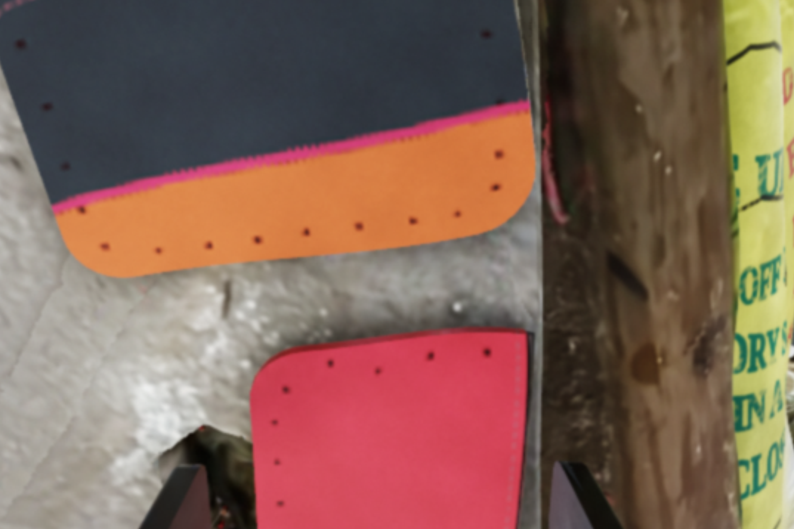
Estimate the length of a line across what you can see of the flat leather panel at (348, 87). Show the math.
True size ~ 11.1 cm
Edge pixels: (23, 129), (526, 65)
Apparent size = sqrt((526 - 23)**2 + (129 - 65)**2) = 507 px
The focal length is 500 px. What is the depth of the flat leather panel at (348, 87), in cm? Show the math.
Depth = focal length * true size / apparent size = 500 * 11.1 / 507 = 10.9 cm
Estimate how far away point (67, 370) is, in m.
0.132
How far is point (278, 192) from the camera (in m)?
0.119
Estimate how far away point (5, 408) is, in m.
0.134
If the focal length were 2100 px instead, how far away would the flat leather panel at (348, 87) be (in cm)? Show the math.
Depth = focal length * true size / apparent size = 2100 * 11.1 / 507 = 46.0 cm
